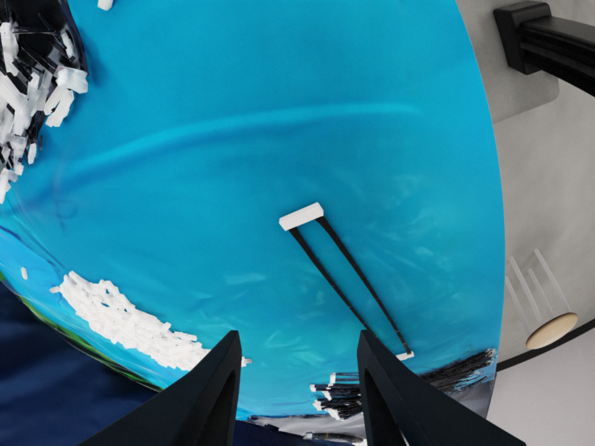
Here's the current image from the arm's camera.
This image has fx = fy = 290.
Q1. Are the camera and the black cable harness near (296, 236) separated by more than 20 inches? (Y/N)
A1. N

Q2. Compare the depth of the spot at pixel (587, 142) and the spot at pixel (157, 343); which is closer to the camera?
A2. The spot at pixel (157, 343)

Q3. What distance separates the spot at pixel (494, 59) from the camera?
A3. Approximately 20.9 inches

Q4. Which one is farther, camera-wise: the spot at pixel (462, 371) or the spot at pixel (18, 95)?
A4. The spot at pixel (462, 371)

